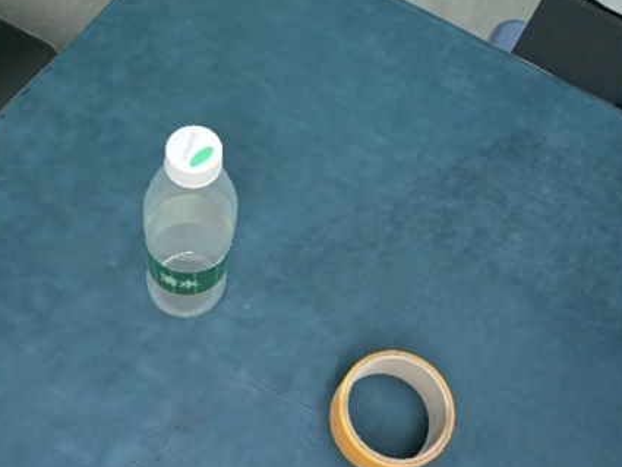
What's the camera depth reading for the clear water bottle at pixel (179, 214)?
About 43.0 cm
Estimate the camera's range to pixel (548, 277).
About 64.7 cm
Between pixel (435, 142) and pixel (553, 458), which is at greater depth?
Pixel (435, 142)
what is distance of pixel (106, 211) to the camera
About 61.9 cm
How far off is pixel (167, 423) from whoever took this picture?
About 54.7 cm
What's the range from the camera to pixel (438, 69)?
About 73.8 cm
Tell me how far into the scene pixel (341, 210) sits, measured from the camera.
About 65.0 cm
